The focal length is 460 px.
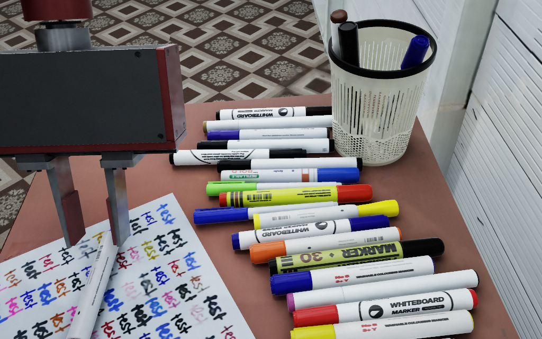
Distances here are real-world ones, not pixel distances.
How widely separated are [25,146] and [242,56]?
6.401ft

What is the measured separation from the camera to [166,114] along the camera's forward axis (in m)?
0.334

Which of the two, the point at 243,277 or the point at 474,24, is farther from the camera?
the point at 474,24

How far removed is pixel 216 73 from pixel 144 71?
6.035ft

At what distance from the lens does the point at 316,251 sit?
39.7 cm

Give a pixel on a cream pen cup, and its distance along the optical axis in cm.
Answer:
(380,33), 47.2 cm

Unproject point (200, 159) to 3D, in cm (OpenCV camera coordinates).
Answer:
(-7.4, -1.0, 48.9)

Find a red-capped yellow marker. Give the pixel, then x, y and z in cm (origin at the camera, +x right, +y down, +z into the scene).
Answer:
(342, 194), at (6.8, 2.4, 43.9)

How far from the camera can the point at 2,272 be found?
0.410m

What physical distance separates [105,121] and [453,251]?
0.307 m

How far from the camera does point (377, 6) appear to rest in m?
1.469

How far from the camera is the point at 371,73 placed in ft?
1.308

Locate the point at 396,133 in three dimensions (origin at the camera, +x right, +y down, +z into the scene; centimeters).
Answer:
(12.3, -3.6, 45.3)

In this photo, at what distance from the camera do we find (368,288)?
0.365 metres

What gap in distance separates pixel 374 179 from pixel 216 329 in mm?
217

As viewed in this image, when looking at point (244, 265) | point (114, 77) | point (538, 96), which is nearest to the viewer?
point (114, 77)

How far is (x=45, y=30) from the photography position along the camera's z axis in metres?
0.321

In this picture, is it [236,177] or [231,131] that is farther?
[231,131]

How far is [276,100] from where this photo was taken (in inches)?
22.79

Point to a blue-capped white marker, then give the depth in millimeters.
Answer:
(229, 175), 466 millimeters
